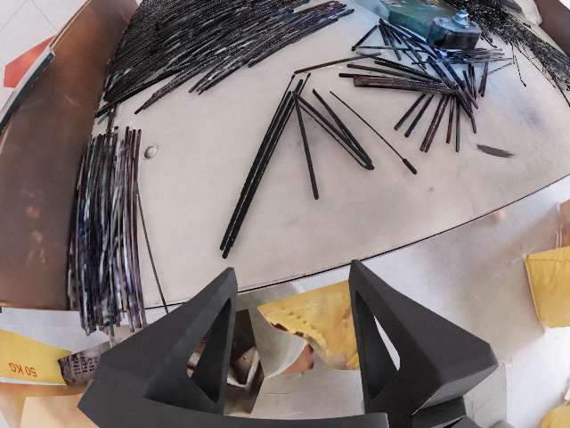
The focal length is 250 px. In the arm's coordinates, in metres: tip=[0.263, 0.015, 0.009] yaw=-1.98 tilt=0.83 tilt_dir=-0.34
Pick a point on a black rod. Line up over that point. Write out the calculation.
Black rod: at (248, 199)
Where the gripper would land: (299, 278)
Error right in the image ≈ -0.036 m
Error up in the image ≈ 0.058 m
Image right, in the arm's axes = (cos(yaw), sin(yaw)) = (cos(-1.98), sin(-1.98)) = (-0.398, -0.917)
Image up, in the arm's axes = (-sin(yaw), cos(yaw)) = (0.917, -0.398)
Move = error right × image right + error up × image up = -0.036 × (-0.398, -0.917) + 0.058 × (0.917, -0.398) = (0.068, 0.010) m
New position = tip + move = (0.263, 0.015) + (0.068, 0.010) = (0.331, 0.025) m
Length of the move = √(0.068² + 0.010²) = 0.069 m
Lined up to begin with (within 0.02 m)? 0.069 ≥ 0.02, so no
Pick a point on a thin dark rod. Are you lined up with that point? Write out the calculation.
Thin dark rod: at (99, 160)
Where the gripper would land: (299, 278)
Error right in the image ≈ -0.212 m
Error up in the image ≈ 0.115 m
Image right, in the arm's axes = (cos(yaw), sin(yaw)) = (cos(-1.98), sin(-1.98)) = (-0.398, -0.917)
Image up, in the arm's axes = (-sin(yaw), cos(yaw)) = (0.917, -0.398)
Move = error right × image right + error up × image up = -0.212 × (-0.398, -0.917) + 0.115 × (0.917, -0.398) = (0.190, 0.149) m
New position = tip + move = (0.263, 0.015) + (0.190, 0.149) = (0.453, 0.164) m
Length of the move = √(0.190² + 0.149²) = 0.241 m
Lined up (within 0.02 m)? 0.241 ≥ 0.02, so no
